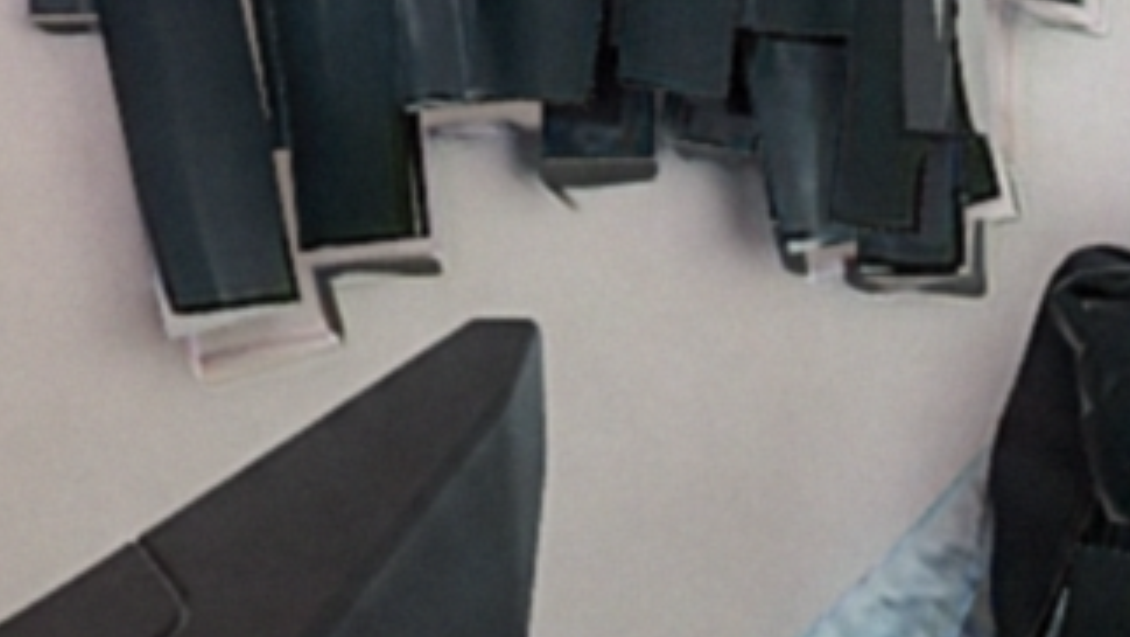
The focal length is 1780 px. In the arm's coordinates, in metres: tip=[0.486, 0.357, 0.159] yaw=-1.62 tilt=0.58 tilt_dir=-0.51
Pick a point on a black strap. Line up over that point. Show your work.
Black strap: at (547, 57)
Going straight down, the gripper lands at: (430, 399)
Gap right in the picture ≈ 0.016 m
Gap up in the picture ≈ 0.059 m
Picture right, in the arm's axes = (cos(yaw), sin(yaw)) = (cos(-1.62), sin(-1.62)) = (-0.049, -0.999)
Picture up, in the arm's axes = (-sin(yaw), cos(yaw)) = (0.999, -0.049)
Move = gap right * picture right + gap up * picture up = 0.016 * (-0.049, -0.999) + 0.059 * (0.999, -0.049) = (0.058, -0.019) m
New position = tip + move = (0.486, 0.357) + (0.058, -0.019) = (0.544, 0.338) m
Length of the move = sqrt(0.058^2 + (-0.019)^2) = 0.061 m
Lined up already (within 0.02 m)? 0.061 >= 0.02, so no
